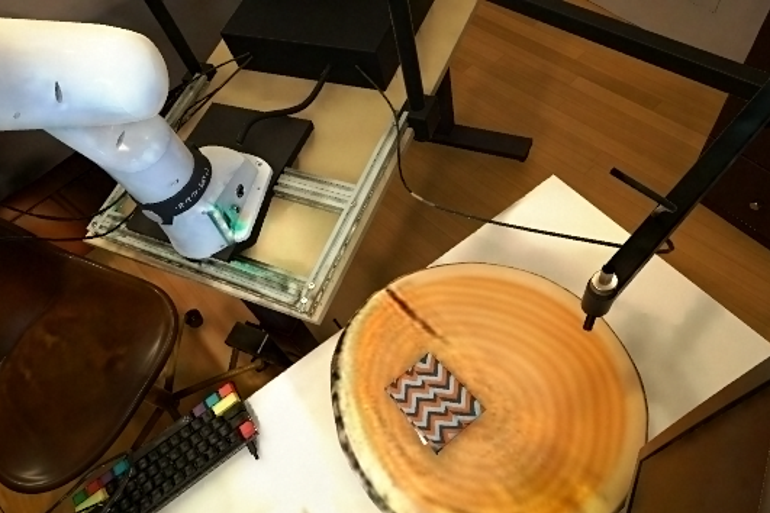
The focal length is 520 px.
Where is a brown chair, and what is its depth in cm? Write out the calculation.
Location: (63, 349)
Endpoints: (84, 256), (84, 473)
Apparent size = 473 − 256 = 217 px
Physical size ≈ 52.8 cm
Depth = focal length × physical size ÷ apparent size = 520 × 52.8 ÷ 217 = 126.5 cm
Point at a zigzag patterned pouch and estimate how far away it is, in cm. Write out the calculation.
Location: (444, 419)
Endpoints: (406, 372), (459, 431)
Apparent size = √((459 − 406)² + (431 − 372)²) = 79 px
Physical size ≈ 9.7 cm
Depth = focal length × physical size ÷ apparent size = 520 × 9.7 ÷ 79 = 63.8 cm
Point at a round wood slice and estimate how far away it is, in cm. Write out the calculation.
Location: (567, 457)
Endpoints: (357, 476), (623, 343)
Apparent size = √((623 − 357)² + (476 − 343)²) = 297 px
Physical size ≈ 37.3 cm
Depth = focal length × physical size ÷ apparent size = 520 × 37.3 ÷ 297 = 65.3 cm
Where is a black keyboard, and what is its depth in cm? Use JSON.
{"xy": [209, 419], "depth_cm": 77.9}
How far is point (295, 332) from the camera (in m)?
1.245
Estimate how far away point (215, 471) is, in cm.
77.1
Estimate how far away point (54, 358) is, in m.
1.286
